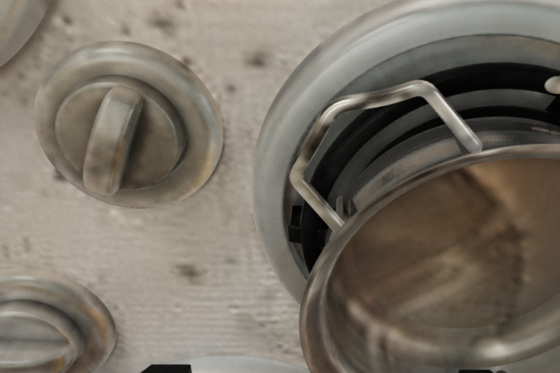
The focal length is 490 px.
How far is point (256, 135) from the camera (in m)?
0.15
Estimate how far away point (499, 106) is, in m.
0.13
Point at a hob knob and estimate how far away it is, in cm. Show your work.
Position in the image: (127, 150)
Edges: (85, 80), (154, 183)
Size in the image = sqrt((154 - 85)^2 + (183 - 80)^2) = 124 px
True size ≈ 3.5 cm
Distance = focal length * true size / size in the image = 490 * 3.5 / 124 = 13.8 cm
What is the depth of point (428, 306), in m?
0.15
